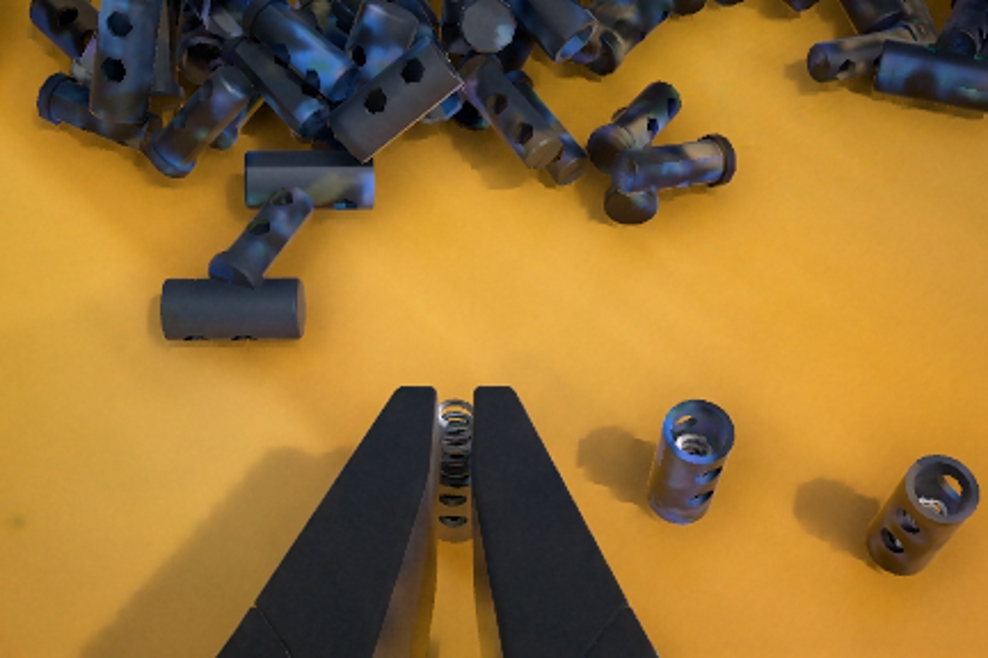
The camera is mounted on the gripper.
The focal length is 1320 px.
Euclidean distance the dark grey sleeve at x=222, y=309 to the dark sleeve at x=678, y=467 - 6 centimeters
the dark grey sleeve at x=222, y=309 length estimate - 2 centimeters
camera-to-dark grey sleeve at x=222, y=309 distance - 17 centimeters
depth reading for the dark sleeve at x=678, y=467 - 15 centimeters
